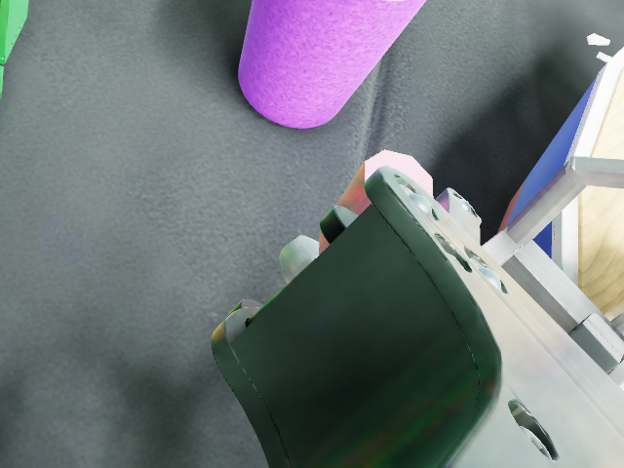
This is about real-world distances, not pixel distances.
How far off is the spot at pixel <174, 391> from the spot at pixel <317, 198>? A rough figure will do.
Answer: 0.10 m.
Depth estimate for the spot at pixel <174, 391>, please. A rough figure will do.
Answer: 0.28 m.
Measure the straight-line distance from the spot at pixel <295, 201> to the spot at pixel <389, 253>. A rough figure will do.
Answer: 0.26 m.
